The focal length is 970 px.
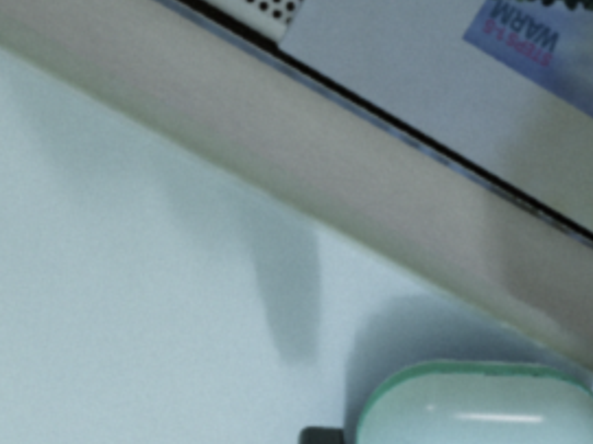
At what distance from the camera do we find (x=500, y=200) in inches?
13.32

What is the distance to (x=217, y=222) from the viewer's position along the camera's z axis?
170 millimetres

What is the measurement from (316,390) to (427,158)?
0.551 ft

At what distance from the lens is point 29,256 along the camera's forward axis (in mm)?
174

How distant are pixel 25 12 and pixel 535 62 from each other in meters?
0.17

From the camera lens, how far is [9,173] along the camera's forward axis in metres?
0.17

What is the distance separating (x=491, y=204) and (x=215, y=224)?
0.17 m

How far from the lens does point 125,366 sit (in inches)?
7.14

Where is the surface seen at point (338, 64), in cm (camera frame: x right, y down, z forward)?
(1.4, -5.3, 32.7)

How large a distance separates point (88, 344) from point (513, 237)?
0.540ft

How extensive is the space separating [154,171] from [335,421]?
59 mm

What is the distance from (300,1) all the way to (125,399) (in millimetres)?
183

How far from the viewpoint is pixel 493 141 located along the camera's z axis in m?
0.33

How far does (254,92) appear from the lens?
290 mm

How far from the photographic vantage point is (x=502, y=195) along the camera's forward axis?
13.48 inches

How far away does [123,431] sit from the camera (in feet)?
0.61

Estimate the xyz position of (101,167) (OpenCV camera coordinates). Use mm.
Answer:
(-33, -9, 167)

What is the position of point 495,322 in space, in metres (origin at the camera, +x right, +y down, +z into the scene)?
(0.036, 0.018, 0.175)
